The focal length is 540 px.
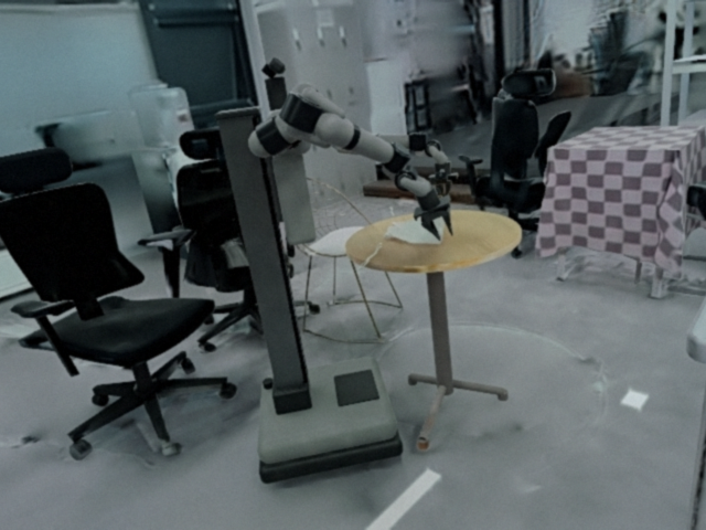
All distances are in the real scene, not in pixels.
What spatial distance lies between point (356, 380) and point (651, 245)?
171.0 centimetres

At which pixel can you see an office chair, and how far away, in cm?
(507, 167), 337.9 cm

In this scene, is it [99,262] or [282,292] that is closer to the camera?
[282,292]

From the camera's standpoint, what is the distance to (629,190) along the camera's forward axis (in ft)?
8.656

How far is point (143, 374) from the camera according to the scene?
90.84 inches

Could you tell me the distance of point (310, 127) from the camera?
1.225 m

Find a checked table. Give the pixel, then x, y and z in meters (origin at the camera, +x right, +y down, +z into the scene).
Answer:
(624,211), at (1.393, -0.274, 2.689)

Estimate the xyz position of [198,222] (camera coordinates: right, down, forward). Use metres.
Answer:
(-0.725, -0.199, 2.542)

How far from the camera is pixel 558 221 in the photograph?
2949 millimetres

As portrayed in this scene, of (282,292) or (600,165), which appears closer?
(282,292)

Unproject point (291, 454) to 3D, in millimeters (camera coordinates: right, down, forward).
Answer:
(-200, 621, 1768)

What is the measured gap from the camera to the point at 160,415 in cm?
220.1

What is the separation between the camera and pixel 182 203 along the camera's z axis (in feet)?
8.136

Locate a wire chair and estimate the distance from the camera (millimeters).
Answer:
(330, 245), 2701 millimeters

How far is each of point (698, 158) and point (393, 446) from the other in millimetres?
2261

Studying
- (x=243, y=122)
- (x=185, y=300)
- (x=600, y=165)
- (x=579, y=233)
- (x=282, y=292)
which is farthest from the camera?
(x=579, y=233)

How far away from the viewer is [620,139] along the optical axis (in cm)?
282.0

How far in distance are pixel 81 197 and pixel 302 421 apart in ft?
4.369

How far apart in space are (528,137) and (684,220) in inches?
39.32

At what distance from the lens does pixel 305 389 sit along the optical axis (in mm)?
1880
